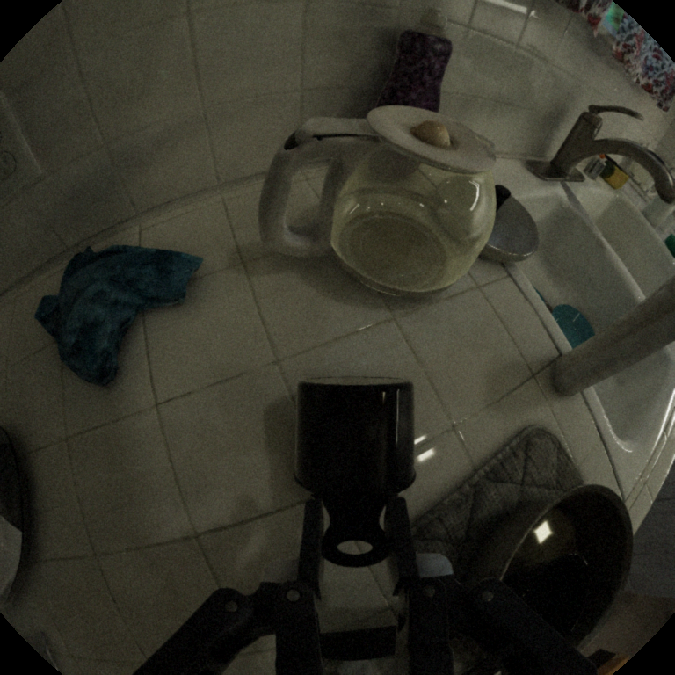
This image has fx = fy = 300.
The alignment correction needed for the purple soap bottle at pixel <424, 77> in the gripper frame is 0.09 m to the right and 0.28 m up.
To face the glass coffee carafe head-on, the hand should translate 0.03 m to the right and 0.12 m up.
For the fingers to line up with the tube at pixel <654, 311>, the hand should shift 0.23 m to the right.
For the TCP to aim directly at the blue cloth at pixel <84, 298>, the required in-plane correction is 0.24 m to the left and 0.07 m up.
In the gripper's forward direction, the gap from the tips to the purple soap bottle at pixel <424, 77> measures 0.24 m.
